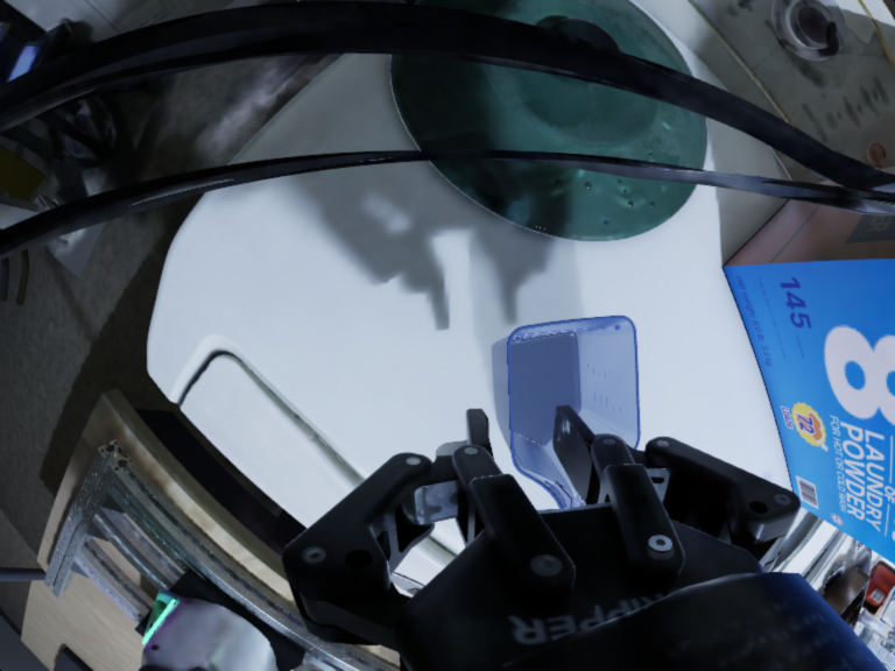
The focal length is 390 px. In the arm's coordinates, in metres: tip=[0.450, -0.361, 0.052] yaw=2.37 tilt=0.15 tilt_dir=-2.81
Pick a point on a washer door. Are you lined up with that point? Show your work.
Washer door: pixel (314, 471)
Where the gripper would land: (496, 402)
Error right in the image ≈ -0.117 m
Error up in the image ≈ -0.057 m
Image right, in the arm's axes = (cos(yaw), sin(yaw)) = (cos(2.37), sin(2.37)) = (-0.717, 0.697)
Image up, in the arm's axes = (-sin(yaw), cos(yaw)) = (-0.697, -0.717)
Move = error right * image right + error up * image up = -0.117 * (-0.717, 0.697) + (-0.057) * (-0.697, -0.717) = (0.124, -0.041) m
Target = tip + move = (0.450, -0.361) + (0.124, -0.041) = (0.574, -0.402) m
Distance to move = sqrt(0.124^2 + (-0.041)^2) = 0.131 m
Lined up (within 0.02 m)? 0.131 >= 0.02, so no
